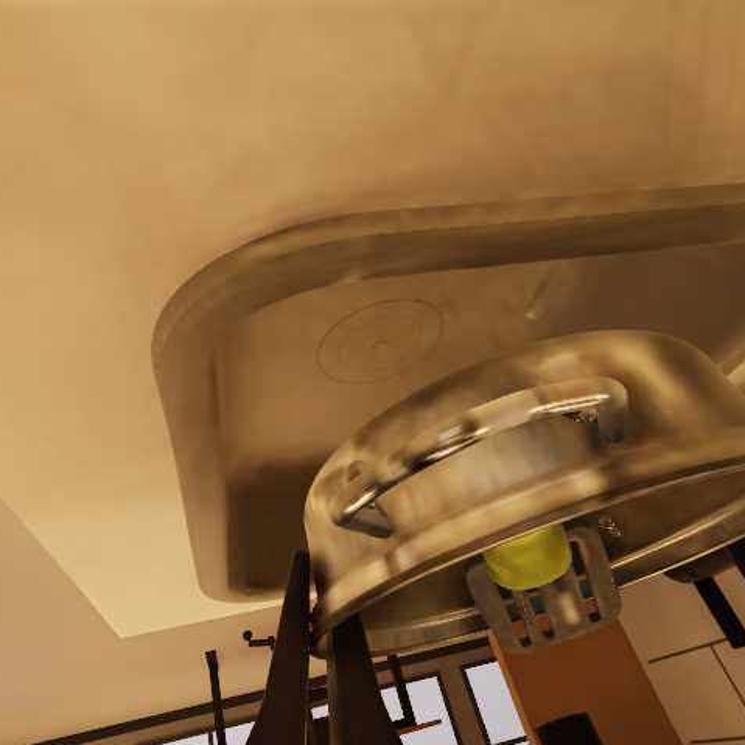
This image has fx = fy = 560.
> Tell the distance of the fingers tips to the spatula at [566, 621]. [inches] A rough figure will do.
3 inches.
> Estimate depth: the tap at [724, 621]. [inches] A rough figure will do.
9 inches.
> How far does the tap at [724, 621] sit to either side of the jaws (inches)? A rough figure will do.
6 inches right.
